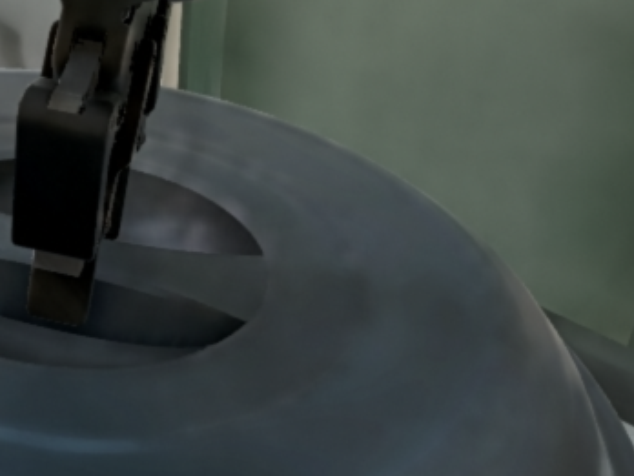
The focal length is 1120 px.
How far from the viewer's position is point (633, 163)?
1.577 m

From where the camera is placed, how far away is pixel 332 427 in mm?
344

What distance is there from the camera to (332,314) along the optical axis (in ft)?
1.326

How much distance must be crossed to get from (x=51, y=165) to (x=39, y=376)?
6.6 centimetres

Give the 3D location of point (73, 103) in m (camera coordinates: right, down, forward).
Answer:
(-0.069, -0.038, 0.312)

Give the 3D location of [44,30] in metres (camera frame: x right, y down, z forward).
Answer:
(-0.494, -0.375, 1.977)

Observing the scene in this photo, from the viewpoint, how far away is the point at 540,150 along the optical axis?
1.647 metres

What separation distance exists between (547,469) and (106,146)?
168 millimetres

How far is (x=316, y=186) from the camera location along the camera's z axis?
487mm

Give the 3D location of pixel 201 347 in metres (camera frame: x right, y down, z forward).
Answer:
(-0.041, 0.038, 0.399)

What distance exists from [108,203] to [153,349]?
2.57 inches

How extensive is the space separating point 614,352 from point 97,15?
1.105ft

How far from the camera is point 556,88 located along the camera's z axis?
1583 mm

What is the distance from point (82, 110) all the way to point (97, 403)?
8.8 centimetres

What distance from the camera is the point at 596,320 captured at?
1.740 meters

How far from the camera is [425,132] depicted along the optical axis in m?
1.742

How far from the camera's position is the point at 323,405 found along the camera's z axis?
353mm
